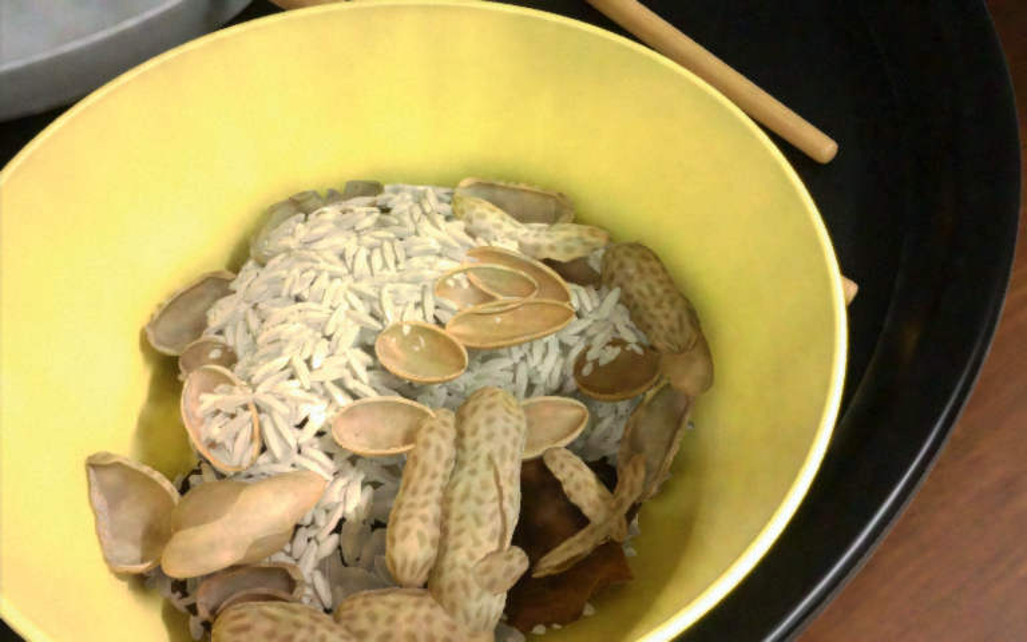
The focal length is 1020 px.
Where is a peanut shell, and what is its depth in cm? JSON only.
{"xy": [417, 558], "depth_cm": 13.9}
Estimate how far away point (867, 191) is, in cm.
20.8
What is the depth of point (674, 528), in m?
0.158
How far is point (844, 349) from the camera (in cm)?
12.5
